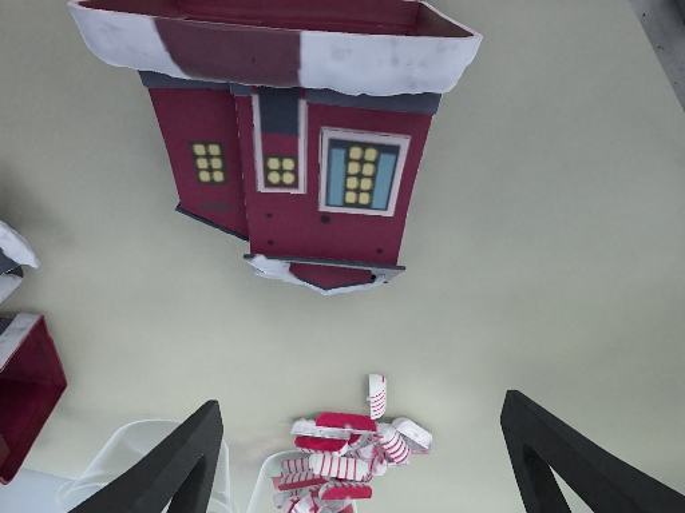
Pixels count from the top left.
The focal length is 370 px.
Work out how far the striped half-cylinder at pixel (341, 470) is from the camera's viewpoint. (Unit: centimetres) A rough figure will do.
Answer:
33
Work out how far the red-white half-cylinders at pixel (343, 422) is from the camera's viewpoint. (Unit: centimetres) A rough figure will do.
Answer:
32
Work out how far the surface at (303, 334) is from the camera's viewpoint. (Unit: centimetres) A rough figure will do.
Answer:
26
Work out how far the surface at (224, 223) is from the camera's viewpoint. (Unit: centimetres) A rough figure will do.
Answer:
14
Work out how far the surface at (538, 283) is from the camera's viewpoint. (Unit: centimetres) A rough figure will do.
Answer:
23
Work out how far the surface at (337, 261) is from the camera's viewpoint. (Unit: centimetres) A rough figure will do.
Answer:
14
